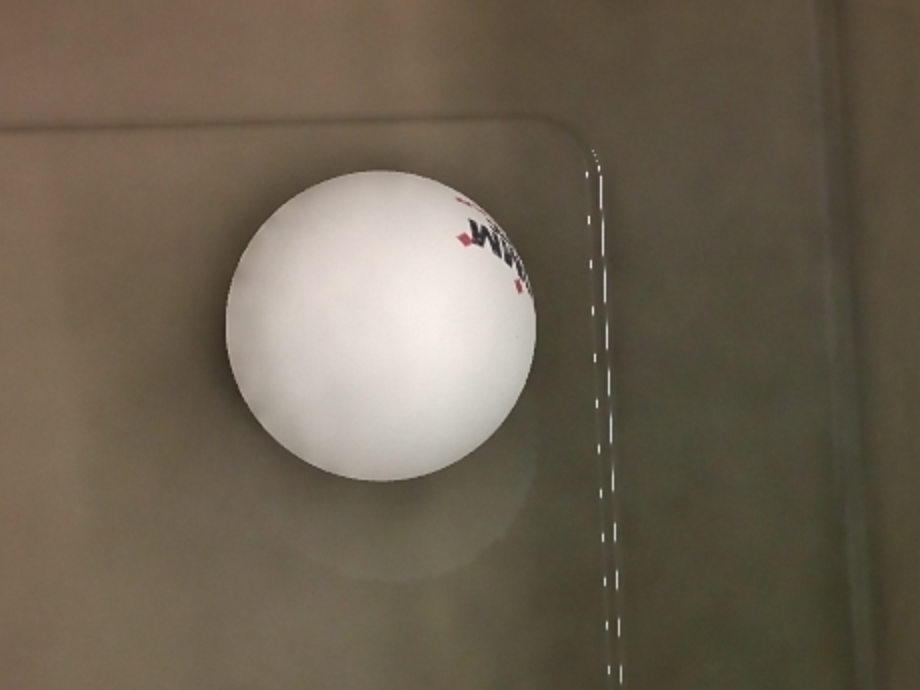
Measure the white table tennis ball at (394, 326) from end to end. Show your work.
Physical size: about 4.0 cm
Edge pixels: (226, 326), (535, 326)
Size in the image = 535 - 226 = 309 px
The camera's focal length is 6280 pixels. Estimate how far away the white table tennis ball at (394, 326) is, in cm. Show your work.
Distance = focal length * physical size / size in the image = 6280 * 4.0 / 309 = 81.3 cm
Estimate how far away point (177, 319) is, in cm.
83.6
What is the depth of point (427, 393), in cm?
79.9
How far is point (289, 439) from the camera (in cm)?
80.9
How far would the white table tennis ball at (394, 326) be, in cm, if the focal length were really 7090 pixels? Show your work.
Distance = focal length * physical size / size in the image = 7090 * 4.0 / 309 = 91.8 cm
